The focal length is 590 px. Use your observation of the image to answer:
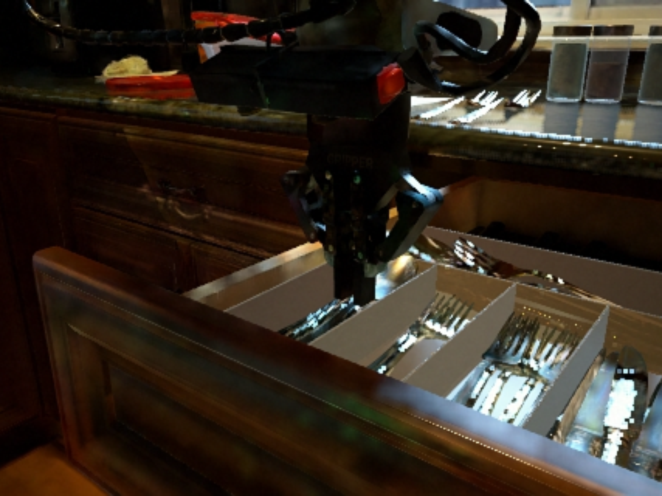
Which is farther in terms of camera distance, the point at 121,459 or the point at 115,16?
the point at 115,16

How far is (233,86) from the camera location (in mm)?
349

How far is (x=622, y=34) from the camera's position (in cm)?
70.3

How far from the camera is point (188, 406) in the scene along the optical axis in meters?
0.305

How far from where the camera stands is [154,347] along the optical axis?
0.964 feet

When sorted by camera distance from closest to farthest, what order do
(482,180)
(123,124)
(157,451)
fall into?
(157,451) < (482,180) < (123,124)

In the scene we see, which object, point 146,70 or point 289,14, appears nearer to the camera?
point 289,14

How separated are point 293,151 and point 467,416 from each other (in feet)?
1.842

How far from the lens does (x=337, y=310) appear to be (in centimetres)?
47.7

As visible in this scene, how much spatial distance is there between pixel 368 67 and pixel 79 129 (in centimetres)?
82.6

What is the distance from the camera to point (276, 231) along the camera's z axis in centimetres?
78.5

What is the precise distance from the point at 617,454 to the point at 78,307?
11.85 inches

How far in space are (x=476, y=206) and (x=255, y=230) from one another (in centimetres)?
29.5

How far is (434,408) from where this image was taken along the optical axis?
213mm

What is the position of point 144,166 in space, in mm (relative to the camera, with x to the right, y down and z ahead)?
(-293, -128, 927)

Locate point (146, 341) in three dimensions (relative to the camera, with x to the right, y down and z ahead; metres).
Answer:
(-0.093, 0.047, 0.297)

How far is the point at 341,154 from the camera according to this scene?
42.3 centimetres
